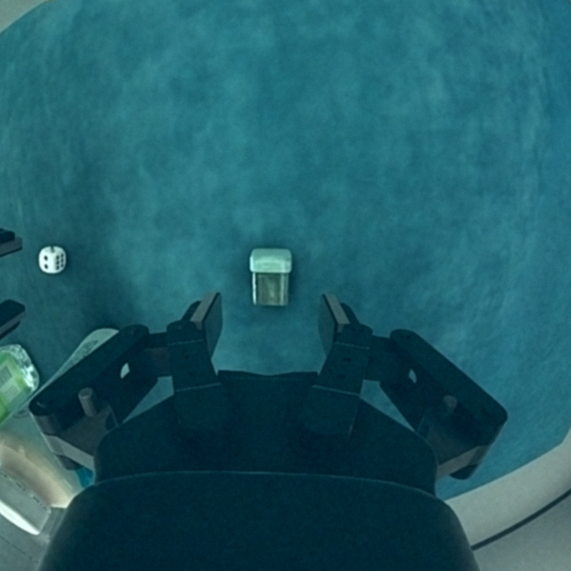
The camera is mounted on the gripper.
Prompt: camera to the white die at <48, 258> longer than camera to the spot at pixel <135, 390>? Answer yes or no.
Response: yes

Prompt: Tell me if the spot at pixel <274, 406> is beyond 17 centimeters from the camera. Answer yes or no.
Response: no

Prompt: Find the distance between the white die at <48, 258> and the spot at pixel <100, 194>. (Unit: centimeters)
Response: roughly 6.7 centimeters

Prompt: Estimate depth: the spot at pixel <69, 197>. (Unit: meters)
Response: roughly 0.183 meters

